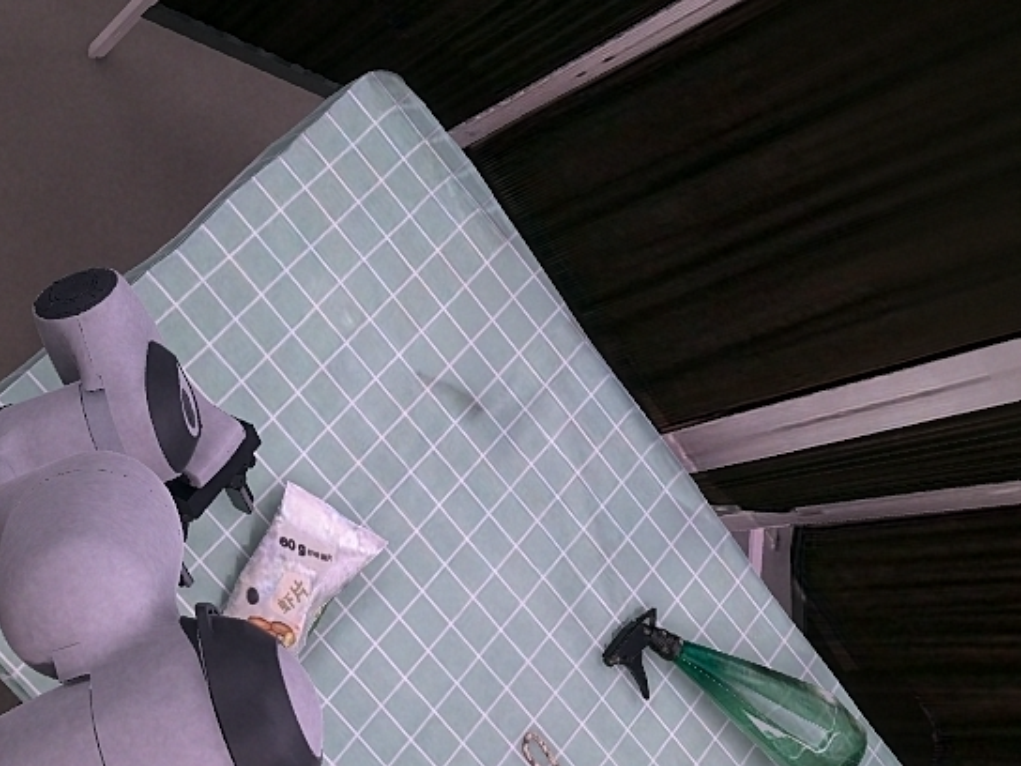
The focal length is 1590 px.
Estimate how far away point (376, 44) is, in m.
2.132
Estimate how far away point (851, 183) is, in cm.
176.6
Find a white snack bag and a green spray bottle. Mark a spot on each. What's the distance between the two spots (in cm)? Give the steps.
White snack bag: pixel (321, 537), depth ≈ 152.5 cm
Green spray bottle: pixel (817, 727), depth ≈ 173.6 cm
Offset across the image ≈ 57.1 cm
Depth offset = 173.6 - 152.5 = 21.1 cm
Distance = sqrt(offset across the image^2 + depth offset^2) = sqrt(57.1^2 + 21.1^2) = 60.9 cm
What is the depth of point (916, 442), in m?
1.912
